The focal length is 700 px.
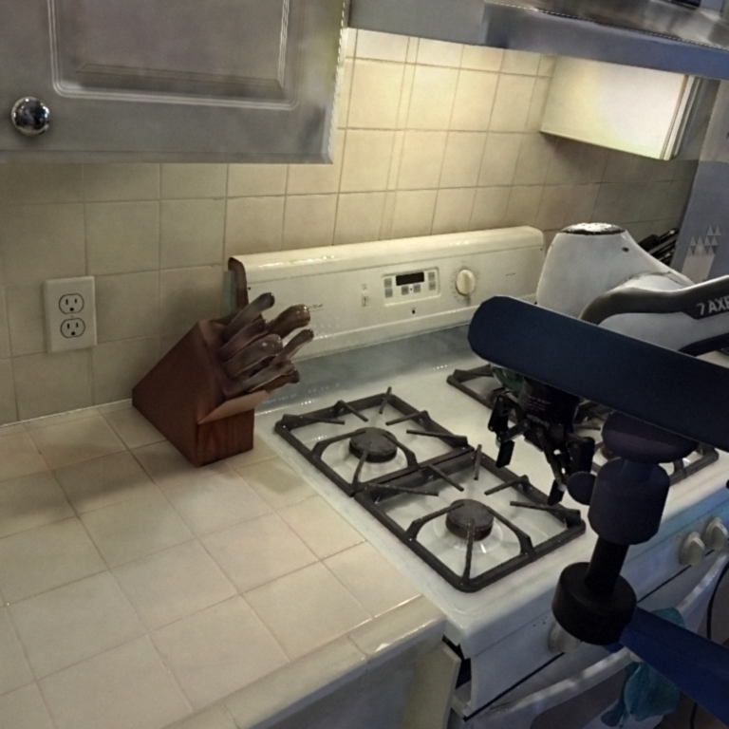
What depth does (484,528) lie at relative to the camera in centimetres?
98.9

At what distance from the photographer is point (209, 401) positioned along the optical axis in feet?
3.056

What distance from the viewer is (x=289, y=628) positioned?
0.768 metres

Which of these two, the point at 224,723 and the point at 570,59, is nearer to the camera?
the point at 224,723

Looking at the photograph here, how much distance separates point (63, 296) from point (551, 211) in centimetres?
111.3

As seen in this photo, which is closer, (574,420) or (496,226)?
(574,420)

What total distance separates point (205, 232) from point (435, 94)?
0.506 m

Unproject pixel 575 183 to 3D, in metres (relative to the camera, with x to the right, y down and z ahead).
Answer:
(0.501, -0.429, 1.651)

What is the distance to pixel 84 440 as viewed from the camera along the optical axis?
3.389ft

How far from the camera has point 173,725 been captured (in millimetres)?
649

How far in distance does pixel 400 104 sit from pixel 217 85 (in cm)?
60.0

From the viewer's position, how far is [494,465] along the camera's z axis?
1128mm

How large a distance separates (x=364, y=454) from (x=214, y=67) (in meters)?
0.598

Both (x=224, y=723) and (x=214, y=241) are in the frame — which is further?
(x=214, y=241)

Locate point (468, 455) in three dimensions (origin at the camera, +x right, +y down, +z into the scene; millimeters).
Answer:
(171, 149, 1144)

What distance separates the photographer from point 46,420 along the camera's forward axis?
1.067 meters

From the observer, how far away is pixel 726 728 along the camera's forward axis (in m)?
1.824
